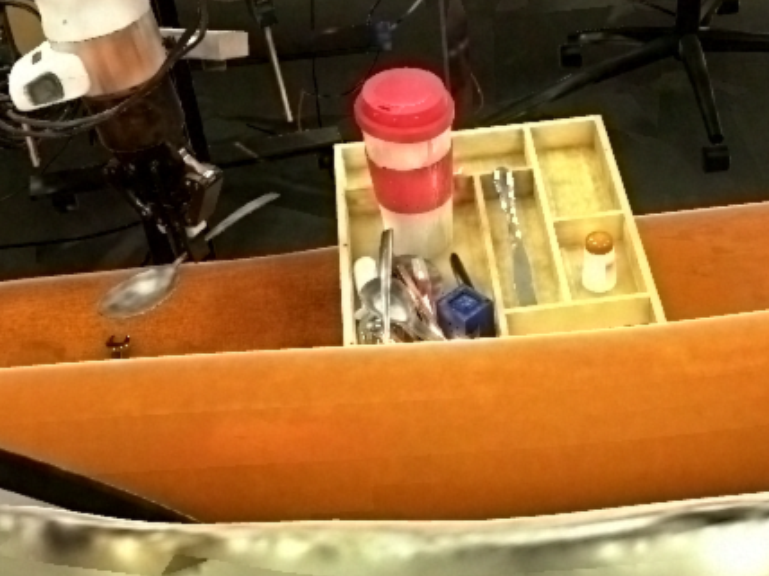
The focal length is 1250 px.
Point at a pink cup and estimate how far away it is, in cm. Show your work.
Pixel: (421, 201)
Edge pixels: (375, 195), (452, 192)
Span in pixels = sqrt((452 - 375)^2 + (195 - 192)^2) = 77 px
Physical span: about 7.7 cm
Depth = focal length * physical span / span in pixels = 1250 * 7.7 / 77 = 125.0 cm
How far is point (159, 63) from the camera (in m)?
1.030
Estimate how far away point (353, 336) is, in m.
1.174
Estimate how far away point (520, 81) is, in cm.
274.4
